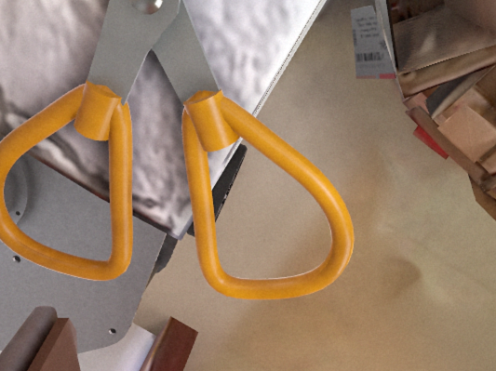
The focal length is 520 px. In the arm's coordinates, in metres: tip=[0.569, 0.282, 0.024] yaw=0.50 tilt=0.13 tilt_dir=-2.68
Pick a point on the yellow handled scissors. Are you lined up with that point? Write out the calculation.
Yellow handled scissors: at (182, 60)
Where the gripper would land: (320, 202)
Error right in the image ≈ -0.041 m
Error up in the image ≈ 0.043 m
Image right, in the arm's axes = (cos(yaw), sin(yaw)) = (cos(0.50), sin(0.50)) = (0.878, 0.479)
Image up, in the arm's axes = (-sin(yaw), cos(yaw)) = (-0.479, 0.878)
Move = error right × image right + error up × image up = -0.041 × (0.878, 0.479) + 0.043 × (-0.479, 0.878) = (-0.057, 0.018) m
Goal = tip + move = (0.569, 0.282) + (-0.057, 0.018) = (0.512, 0.300) m
Distance to move = √((-0.057)² + 0.018²) = 0.060 m
Lined up (within 0.02 m)? 0.060 ≥ 0.02, so no
